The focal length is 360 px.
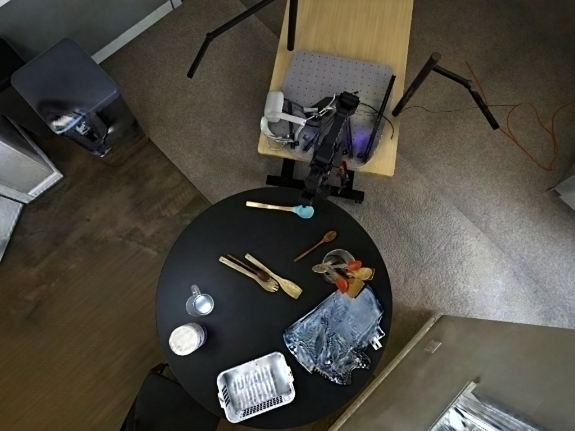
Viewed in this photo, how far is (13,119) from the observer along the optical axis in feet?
7.235

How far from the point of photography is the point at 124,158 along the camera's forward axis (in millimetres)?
2509

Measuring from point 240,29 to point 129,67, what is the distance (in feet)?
2.867

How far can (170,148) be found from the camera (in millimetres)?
2568

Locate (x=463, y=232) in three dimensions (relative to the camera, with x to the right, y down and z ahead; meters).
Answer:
(1.218, 0.115, 2.525)

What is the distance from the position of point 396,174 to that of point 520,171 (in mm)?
909

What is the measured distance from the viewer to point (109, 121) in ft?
6.815

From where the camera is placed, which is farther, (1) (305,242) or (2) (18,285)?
(2) (18,285)

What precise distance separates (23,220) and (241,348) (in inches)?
72.57

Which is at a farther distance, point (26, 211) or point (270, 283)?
point (26, 211)

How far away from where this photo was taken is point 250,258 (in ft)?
5.472

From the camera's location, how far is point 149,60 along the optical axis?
8.881 feet

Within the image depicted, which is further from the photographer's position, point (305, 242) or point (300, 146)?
point (300, 146)

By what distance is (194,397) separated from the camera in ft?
5.057

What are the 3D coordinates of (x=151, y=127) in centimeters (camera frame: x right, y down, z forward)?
(-96.8, -62.5, 259.5)

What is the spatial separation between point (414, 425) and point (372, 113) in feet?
4.811

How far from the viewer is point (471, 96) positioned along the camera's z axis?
275.4 cm
